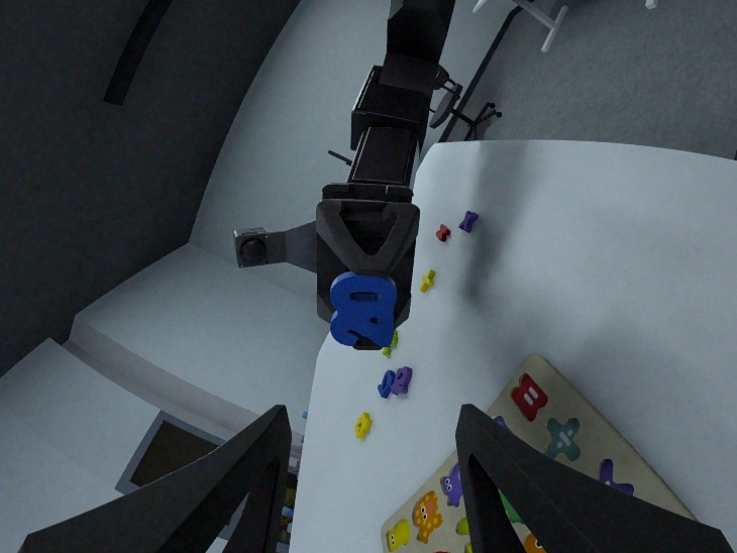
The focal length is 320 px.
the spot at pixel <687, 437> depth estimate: 77 millimetres
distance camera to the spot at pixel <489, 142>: 444 millimetres
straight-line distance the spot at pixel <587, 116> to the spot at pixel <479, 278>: 1734 millimetres
